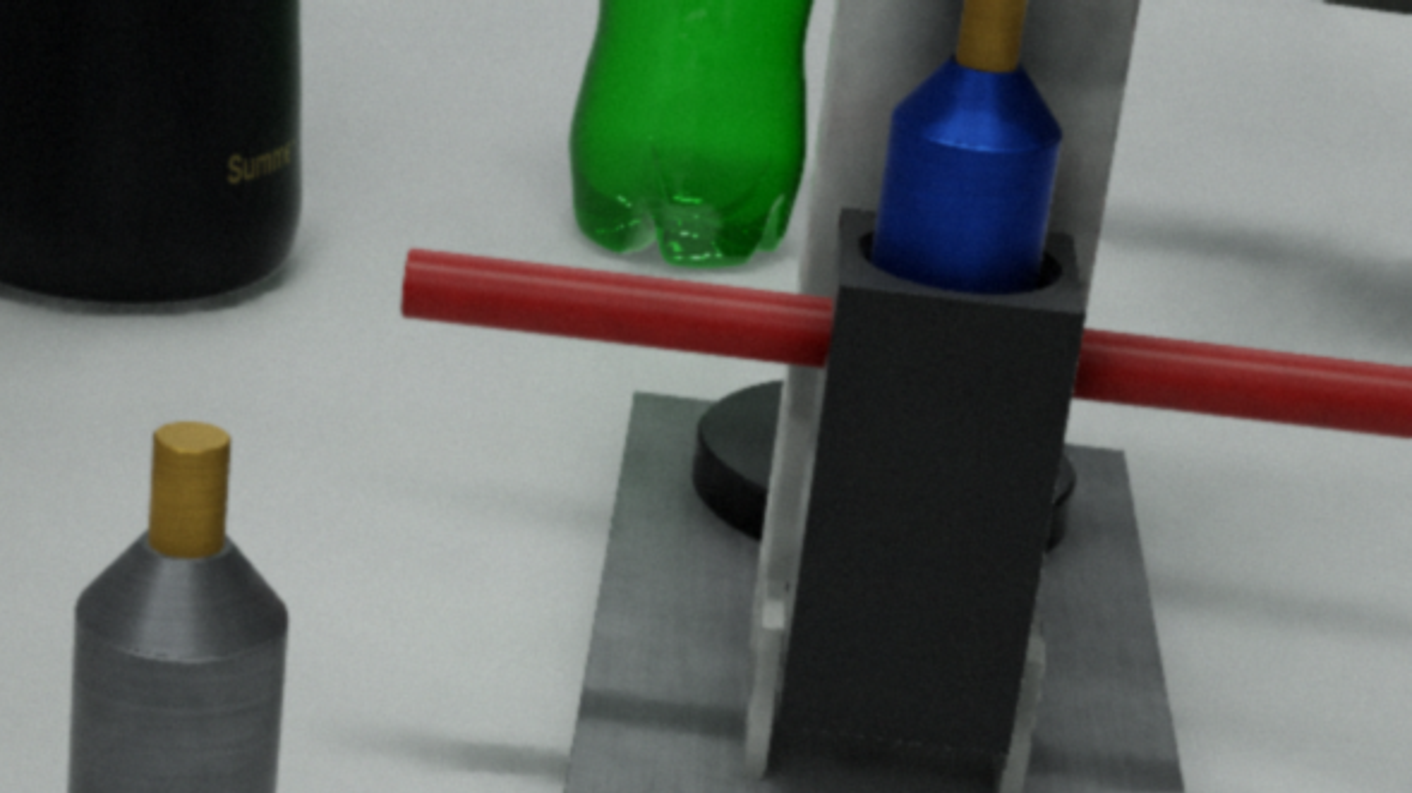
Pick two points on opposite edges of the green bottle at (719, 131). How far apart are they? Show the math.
Physical size ≈ 6.1 cm
Endpoints: (570, 125), (807, 136)
Size in the image = √((807 - 570)² + (136 - 125)²) = 237 px
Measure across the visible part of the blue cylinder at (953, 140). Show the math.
Physical size ≈ 2.8 cm
Endpoints: (889, 131), (1059, 156)
Size in the image = √((1059 - 889)² + (156 - 131)²) = 172 px
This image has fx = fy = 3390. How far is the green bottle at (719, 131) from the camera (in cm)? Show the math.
Depth = focal length · physical size / size in the image = 3390 · 6.1 / 237 = 87.3 cm
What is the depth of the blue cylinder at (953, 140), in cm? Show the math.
Depth = focal length · physical size / size in the image = 3390 · 2.8 / 172 = 55.2 cm
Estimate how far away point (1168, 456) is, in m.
0.794
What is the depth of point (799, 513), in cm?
60.3
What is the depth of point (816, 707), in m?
0.580
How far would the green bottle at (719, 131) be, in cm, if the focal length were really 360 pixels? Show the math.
Depth = focal length · physical size / size in the image = 360 · 6.1 / 237 = 9.3 cm
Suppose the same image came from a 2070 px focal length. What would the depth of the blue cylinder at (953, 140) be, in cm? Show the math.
Depth = focal length · physical size / size in the image = 2070 · 2.8 / 172 = 33.7 cm
